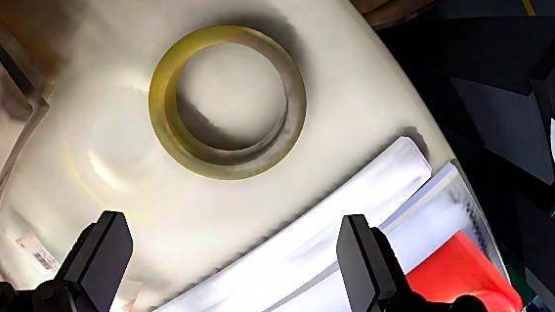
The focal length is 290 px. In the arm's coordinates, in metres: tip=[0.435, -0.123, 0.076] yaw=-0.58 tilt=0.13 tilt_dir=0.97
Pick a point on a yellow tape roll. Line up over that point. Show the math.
Yellow tape roll: pixel (178, 135)
Spot straight below the gripper: (240, 147)
Offset right in the image ~ -0.036 m
Offset up in the image ~ 0.016 m
Image right, in the arm's axes = (cos(yaw), sin(yaw)) = (cos(-0.58), sin(-0.58)) = (0.836, -0.548)
Image up, in the arm's axes = (-sin(yaw), cos(yaw)) = (0.548, 0.836)
Move = offset right * image right + offset up * image up = -0.036 * (0.836, -0.548) + 0.016 * (0.548, 0.836) = (-0.021, 0.033) m
New position = tip + move = (0.435, -0.123) + (-0.021, 0.033) = (0.414, -0.090) m
Length of the move = sqrt((-0.021)**2 + 0.033**2) = 0.039 m
Lined up before moving (within 0.02 m)? 0.039 >= 0.02, so no
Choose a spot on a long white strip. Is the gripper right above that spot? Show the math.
Long white strip: pixel (400, 174)
Spot straight below the gripper: (240, 147)
Offset right in the image ~ 0.108 m
Offset up in the image ~ -0.014 m
Image right, in the arm's axes = (cos(yaw), sin(yaw)) = (cos(-0.58), sin(-0.58)) = (0.836, -0.548)
Image up, in the arm's axes = (-sin(yaw), cos(yaw)) = (0.548, 0.836)
Move = offset right * image right + offset up * image up = 0.108 * (0.836, -0.548) + (-0.014) * (0.548, 0.836) = (0.083, -0.071) m
New position = tip + move = (0.435, -0.123) + (0.083, -0.071) = (0.518, -0.194) m
Length of the move = sqrt(0.083**2 + (-0.071)**2) = 0.109 m
Lined up (within 0.02 m)? 0.109 >= 0.02, so no
